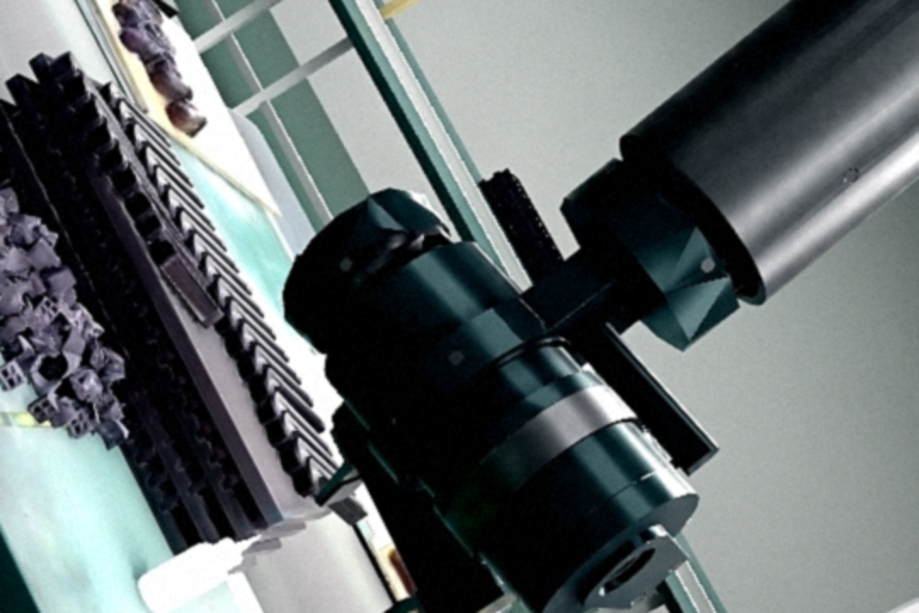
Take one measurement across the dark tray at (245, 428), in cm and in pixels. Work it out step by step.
Actual size ≈ 40.4 cm
Edges: (69, 144), (302, 522)
Size in pixels = √((302 − 69)² + (522 − 144)²) = 444 px
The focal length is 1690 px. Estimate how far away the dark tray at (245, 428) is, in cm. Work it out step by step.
Distance from the camera = focal length × actual size / size in pixels = 1690 × 40.4 / 444 = 153.8 cm
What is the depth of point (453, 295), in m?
0.493
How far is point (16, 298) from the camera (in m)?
1.431
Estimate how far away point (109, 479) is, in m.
1.478
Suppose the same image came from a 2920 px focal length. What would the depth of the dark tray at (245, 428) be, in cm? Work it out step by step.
Distance from the camera = focal length × actual size / size in pixels = 2920 × 40.4 / 444 = 265.7 cm
